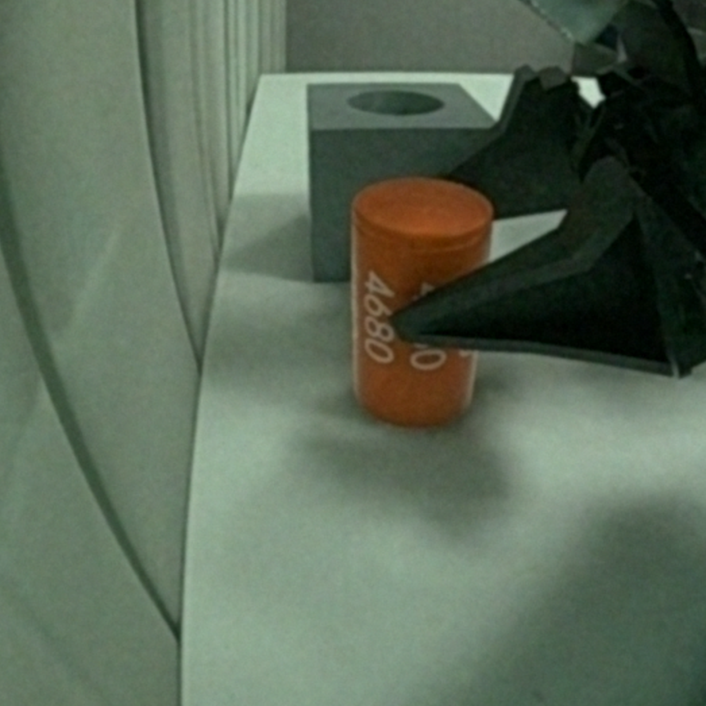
1. Say whether the point at x=155, y=604 is located less than 0.069 metres from the camera that shot this. (Y/N)
N
2. how far away is the point at x=15, y=81 from the camera in this shot
About 0.087 metres
3. How much distance separates the camera from the point at x=373, y=251?
About 0.189 metres
4. Camera-to-point at x=585, y=305 range?
About 0.169 metres
